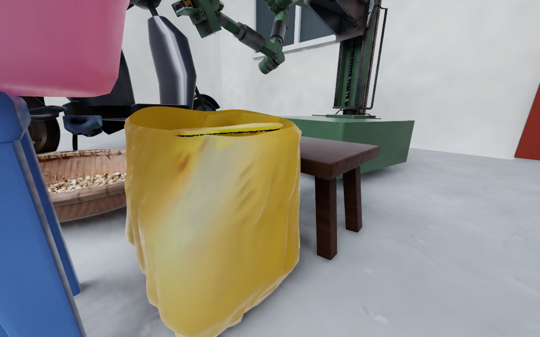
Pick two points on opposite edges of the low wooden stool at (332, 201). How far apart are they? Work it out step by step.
True size ≈ 24.6 cm
Opposite edges: (325, 258), (340, 141)
Size in pixels = √((340 - 325)² + (258 - 141)²) = 118 px
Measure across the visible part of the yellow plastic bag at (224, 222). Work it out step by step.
True size ≈ 22.4 cm
Opposite edges: (126, 221), (298, 223)
Size in pixels = √((298 - 126)² + (223 - 221)²) = 172 px
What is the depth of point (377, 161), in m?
0.82
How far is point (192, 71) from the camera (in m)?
1.45
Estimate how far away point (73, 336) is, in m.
0.19
